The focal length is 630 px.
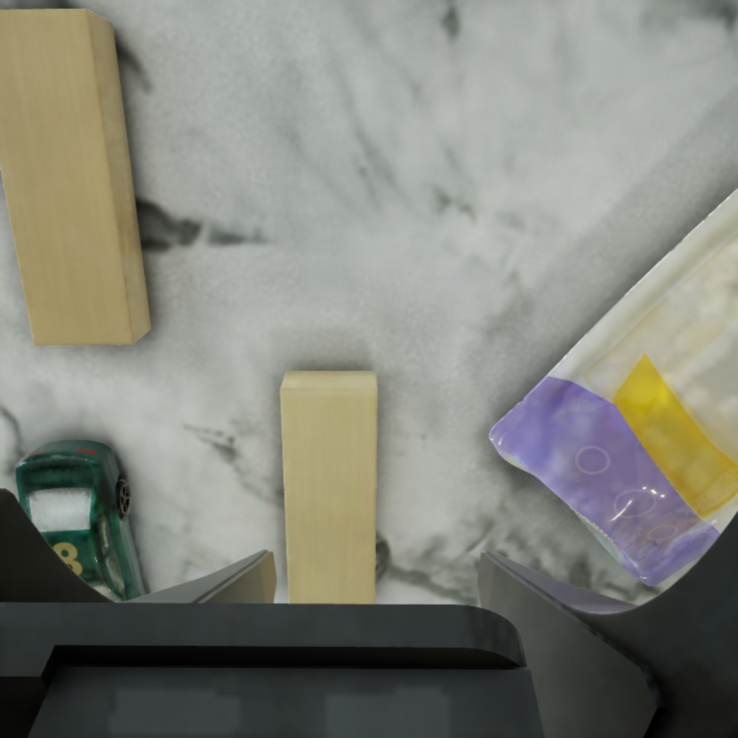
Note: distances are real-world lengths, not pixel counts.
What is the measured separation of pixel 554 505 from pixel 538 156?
0.334ft

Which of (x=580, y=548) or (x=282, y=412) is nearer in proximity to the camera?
(x=282, y=412)

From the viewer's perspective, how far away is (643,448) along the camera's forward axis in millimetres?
154

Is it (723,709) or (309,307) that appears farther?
(309,307)

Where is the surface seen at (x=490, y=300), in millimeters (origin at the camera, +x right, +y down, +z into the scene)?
(33, -19, 172)

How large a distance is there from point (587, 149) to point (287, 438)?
0.349ft

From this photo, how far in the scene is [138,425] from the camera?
18.2 centimetres

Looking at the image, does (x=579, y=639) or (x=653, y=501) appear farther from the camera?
(x=653, y=501)

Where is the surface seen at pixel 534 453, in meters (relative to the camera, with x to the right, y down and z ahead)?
(0.043, 0.022, 0.163)

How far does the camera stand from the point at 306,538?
177 mm

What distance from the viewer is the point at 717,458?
15.3 cm

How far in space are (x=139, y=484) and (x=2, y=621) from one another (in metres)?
0.156

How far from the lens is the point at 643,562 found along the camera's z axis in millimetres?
176

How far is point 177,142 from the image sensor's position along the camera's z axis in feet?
0.517

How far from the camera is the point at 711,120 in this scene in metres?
0.158

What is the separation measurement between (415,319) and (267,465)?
6.1 centimetres

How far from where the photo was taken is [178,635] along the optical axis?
3.9cm

